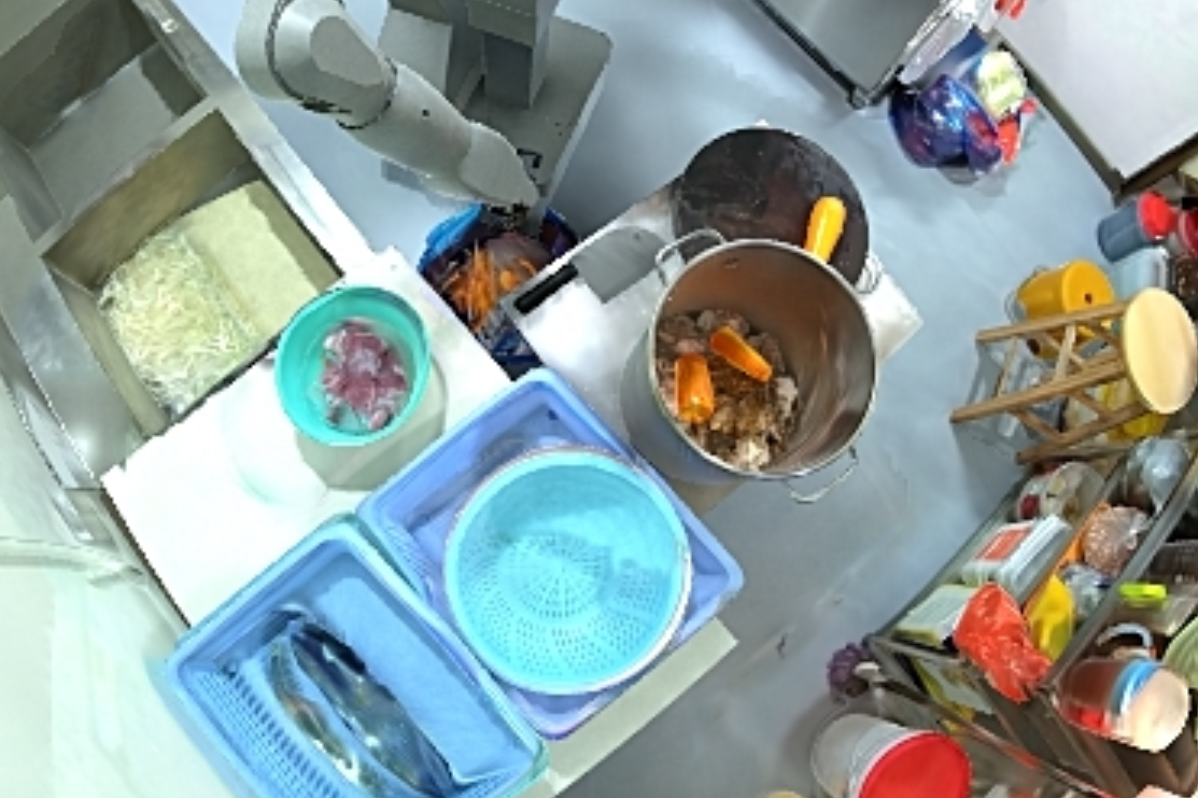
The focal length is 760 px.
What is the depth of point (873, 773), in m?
1.38
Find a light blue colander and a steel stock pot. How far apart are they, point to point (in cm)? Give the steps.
Light blue colander: pixel (544, 541), depth ~ 105.5 cm
Steel stock pot: pixel (747, 279), depth ~ 105.9 cm
Offset in the image plane ~ 47.5 cm
Depth offset = 105.9 - 105.5 = 0.4 cm
Distance = sqrt(offset in the image plane**2 + depth offset**2) = sqrt(47.5**2 + 0.4**2) = 47.5 cm
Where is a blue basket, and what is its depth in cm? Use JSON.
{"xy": [395, 625], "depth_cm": 98.4}
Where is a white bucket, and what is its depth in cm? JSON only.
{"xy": [876, 793], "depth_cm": 137.3}
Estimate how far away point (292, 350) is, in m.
1.08
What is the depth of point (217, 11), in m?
2.21
